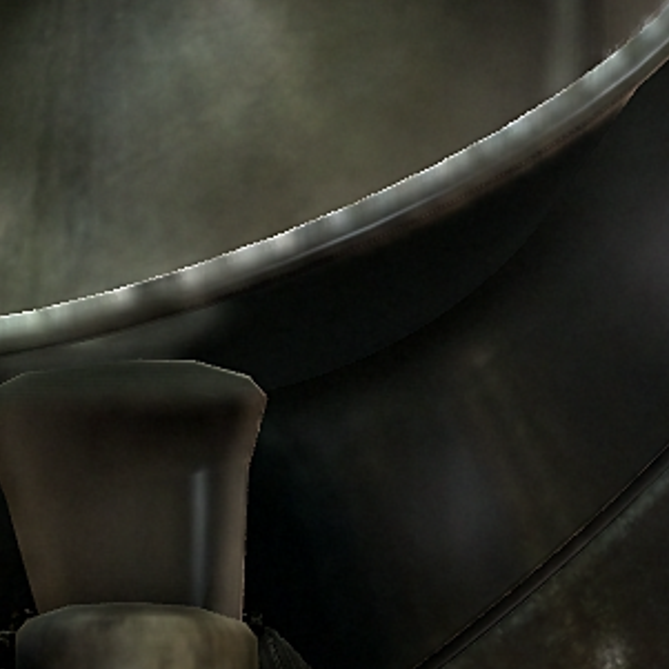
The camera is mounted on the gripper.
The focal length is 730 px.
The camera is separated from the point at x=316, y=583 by 12.3 centimetres.
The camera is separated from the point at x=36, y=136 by 14.3 centimetres.
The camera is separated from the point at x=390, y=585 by 12.2 centimetres.
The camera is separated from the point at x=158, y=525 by 6.7 centimetres.
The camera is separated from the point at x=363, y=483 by 12.7 centimetres.
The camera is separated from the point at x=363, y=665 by 11.9 centimetres.
